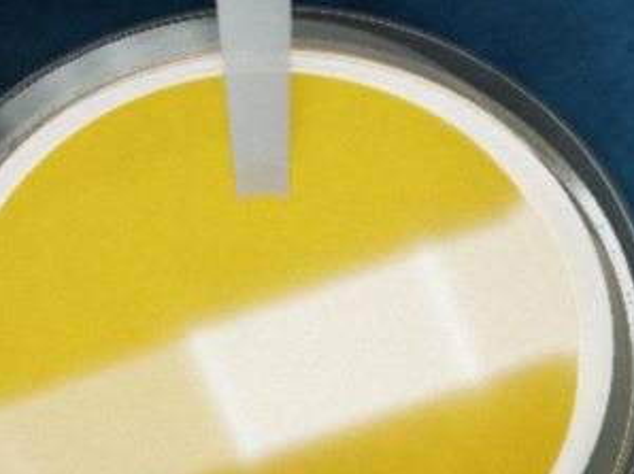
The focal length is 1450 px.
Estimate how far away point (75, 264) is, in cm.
23.8
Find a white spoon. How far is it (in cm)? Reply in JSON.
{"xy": [269, 20], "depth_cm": 20.6}
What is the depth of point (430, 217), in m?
0.234
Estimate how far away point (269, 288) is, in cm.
24.0
